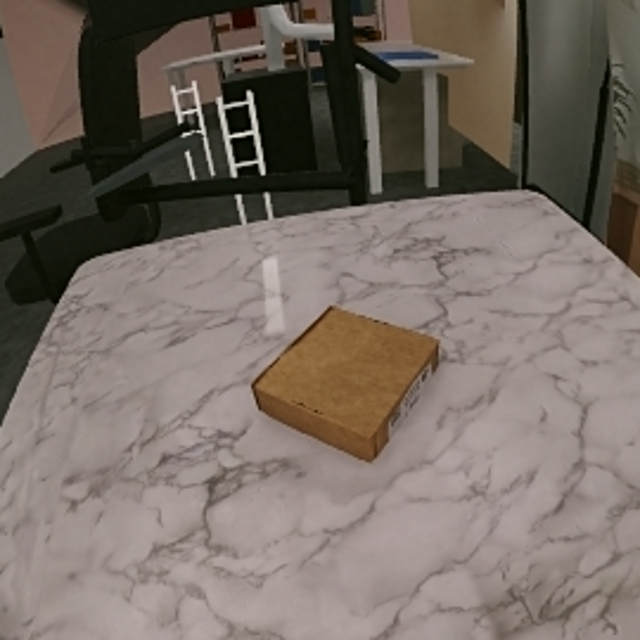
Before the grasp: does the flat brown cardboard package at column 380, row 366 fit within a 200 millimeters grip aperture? yep
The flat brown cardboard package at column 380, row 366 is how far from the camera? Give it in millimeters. about 353 millimeters
